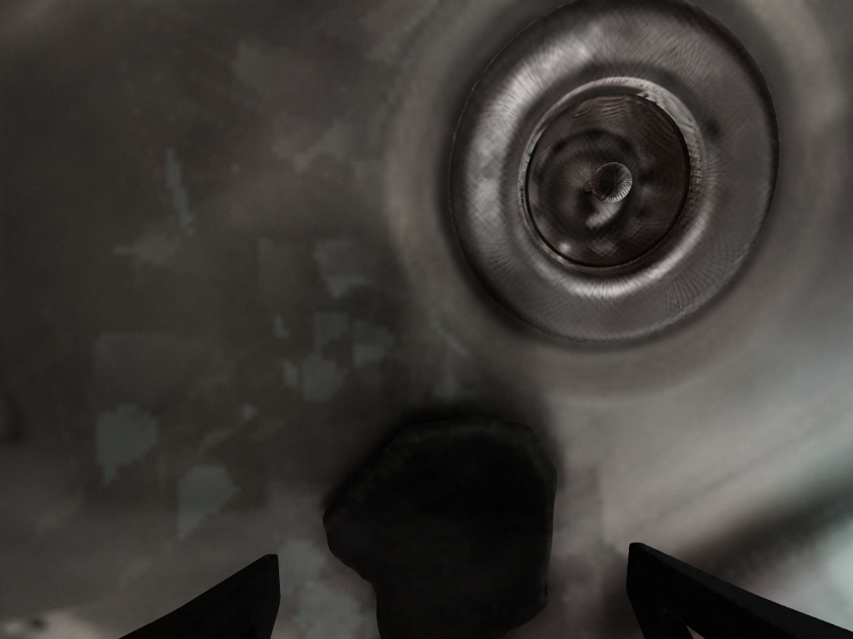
finger alignment to the sink drain strainer: Right: 6.0 centimeters, then up: 9.9 centimeters
fingertip plane to the sink drain strainer: 4.3 centimeters
depth of pixel (269, 545): 13.4 centimeters
pixel (269, 545) left-right offset from the fingertips: Left: 5.7 centimeters
pixel (150, 162) horizontal side vs hand: Left
pixel (85, 294) lateral offset from the fingertips: Left: 10.0 centimeters
pixel (85, 294) depth along approach from the gripper tips: 1.8 centimeters
lens-to-pixel (150, 162) distance: 10.7 centimeters
